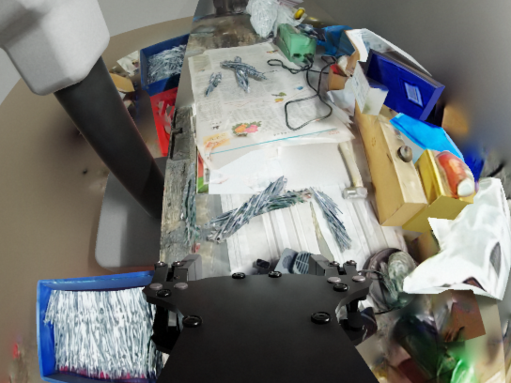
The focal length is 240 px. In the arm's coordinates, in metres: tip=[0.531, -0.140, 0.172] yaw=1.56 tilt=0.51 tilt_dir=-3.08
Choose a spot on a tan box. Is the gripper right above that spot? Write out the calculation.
Tan box: at (402, 182)
Where the gripper would land: (258, 299)
Gap right in the picture ≈ 0.249 m
Gap up in the picture ≈ 0.161 m
Picture right, in the arm's axes = (cos(yaw), sin(yaw)) = (cos(1.56), sin(1.56)) = (0.011, 1.000)
Picture up, in the arm's axes = (-sin(yaw), cos(yaw)) = (-1.000, 0.011)
Move = gap right × picture right + gap up × picture up = 0.249 × (0.011, 1.000) + 0.161 × (-1.000, 0.011) = (-0.158, 0.251) m
Goal = tip + move = (0.531, -0.140) + (-0.158, 0.251) = (0.373, 0.111) m
Length of the move = √((-0.158)² + 0.251²) = 0.297 m
Lined up (within 0.02 m)? 0.297 ≥ 0.02, so no
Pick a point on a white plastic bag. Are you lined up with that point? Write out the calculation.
White plastic bag: at (470, 237)
Where the gripper would land: (258, 299)
Gap right in the picture ≈ 0.350 m
Gap up in the picture ≈ 0.043 m
Picture right, in the arm's axes = (cos(yaw), sin(yaw)) = (cos(1.56), sin(1.56)) = (0.011, 1.000)
Picture up, in the arm's axes = (-sin(yaw), cos(yaw)) = (-1.000, 0.011)
Move = gap right × picture right + gap up × picture up = 0.350 × (0.011, 1.000) + 0.043 × (-1.000, 0.011) = (-0.039, 0.350) m
Goal = tip + move = (0.531, -0.140) + (-0.039, 0.350) = (0.492, 0.210) m
Length of the move = √((-0.039)² + 0.350²) = 0.352 m
Lined up (within 0.02 m)? 0.352 ≥ 0.02, so no
